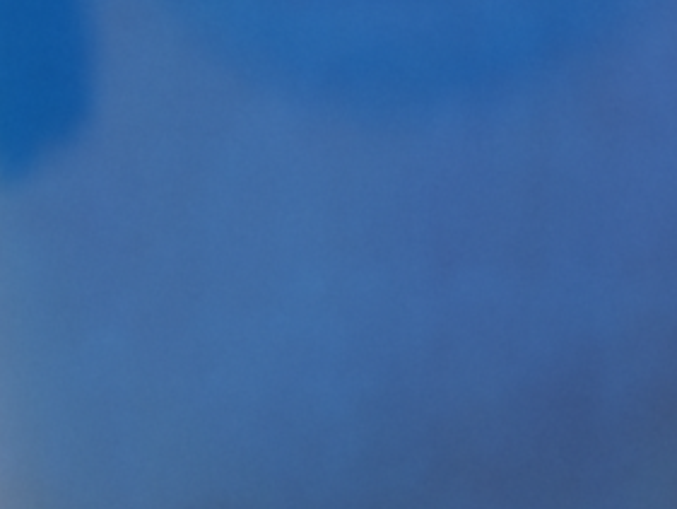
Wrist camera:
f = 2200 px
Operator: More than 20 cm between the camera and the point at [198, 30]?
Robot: No.
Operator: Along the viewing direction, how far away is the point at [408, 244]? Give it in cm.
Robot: Approximately 8.8 cm.
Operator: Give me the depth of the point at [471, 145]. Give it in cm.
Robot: Approximately 8.5 cm.
